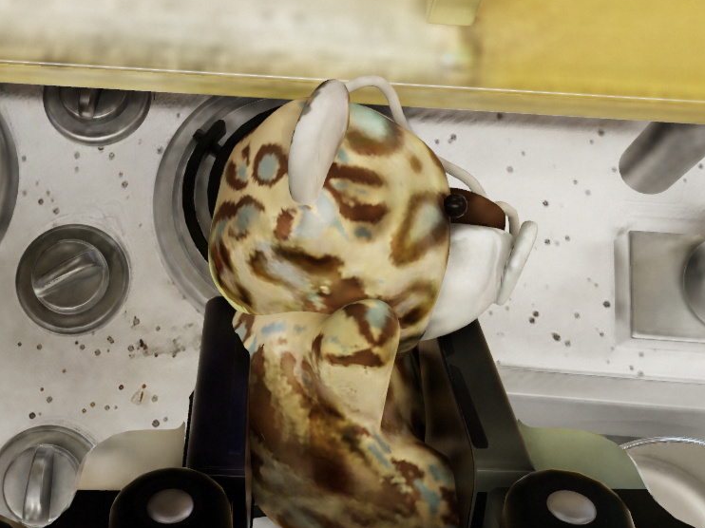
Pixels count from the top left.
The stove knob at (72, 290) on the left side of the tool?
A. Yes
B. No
A
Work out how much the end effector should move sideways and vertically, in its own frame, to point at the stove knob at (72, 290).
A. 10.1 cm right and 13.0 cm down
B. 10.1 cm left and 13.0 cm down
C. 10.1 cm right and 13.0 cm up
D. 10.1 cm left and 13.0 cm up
B
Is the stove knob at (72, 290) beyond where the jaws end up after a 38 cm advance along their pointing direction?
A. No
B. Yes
A
